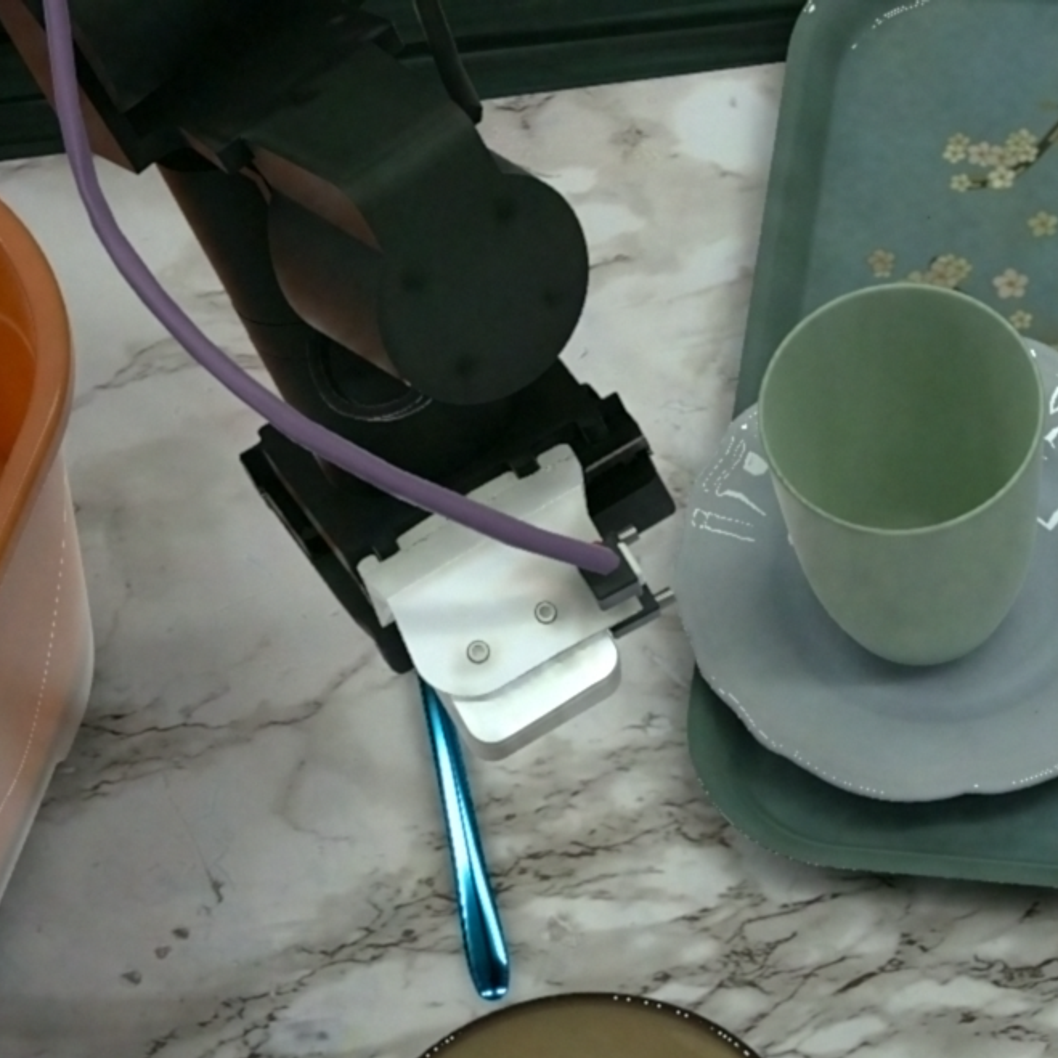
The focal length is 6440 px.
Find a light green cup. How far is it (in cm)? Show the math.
Position in the image: (851, 443)
Edges: (770, 473), (1041, 473)
Span in pixels = 1041 - 770 = 271 px
Actual span ≈ 7.3 cm
Distance from the camera = focal length * actual span / span in pixels = 6440 * 7.3 / 271 = 173.5 cm
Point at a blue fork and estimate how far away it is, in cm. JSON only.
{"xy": [479, 923], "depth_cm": 180.2}
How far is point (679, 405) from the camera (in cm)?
187.8
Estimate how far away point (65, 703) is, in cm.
181.7
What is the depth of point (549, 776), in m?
1.83
